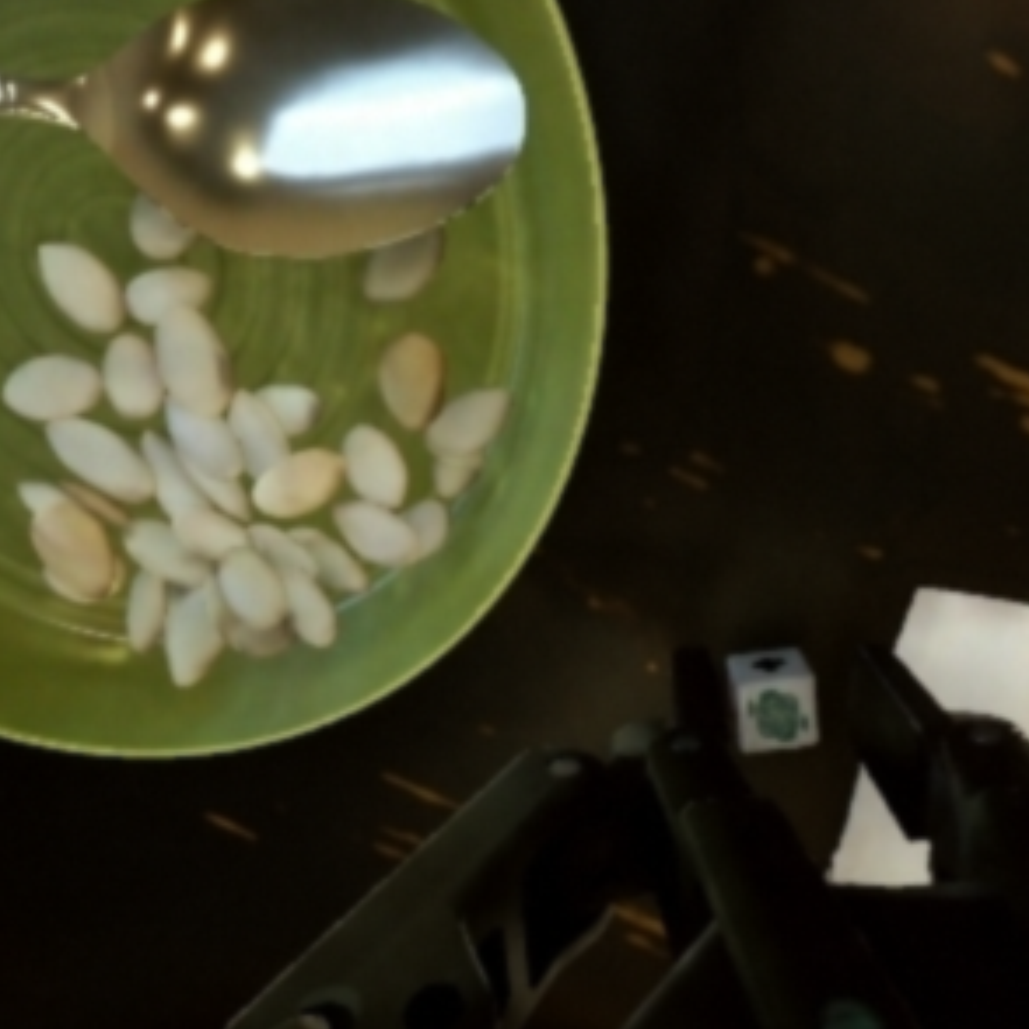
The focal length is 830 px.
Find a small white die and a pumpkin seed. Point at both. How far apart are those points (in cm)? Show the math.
Small white die: pixel (764, 677), depth ≈ 16.7 cm
Pumpkin seed: pixel (57, 397), depth ≈ 16.1 cm
Offset across the image ≈ 14.8 cm
Depth offset = 16.7 − 16.1 = 0.6 cm
Straight-line distance = √(offset across the image² + depth offset²) = √(14.8² + 0.6²) = 14.8 cm
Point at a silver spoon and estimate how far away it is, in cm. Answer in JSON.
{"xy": [323, 138], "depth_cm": 14.4}
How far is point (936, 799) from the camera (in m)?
0.131
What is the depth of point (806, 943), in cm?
7.9
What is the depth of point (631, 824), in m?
0.119
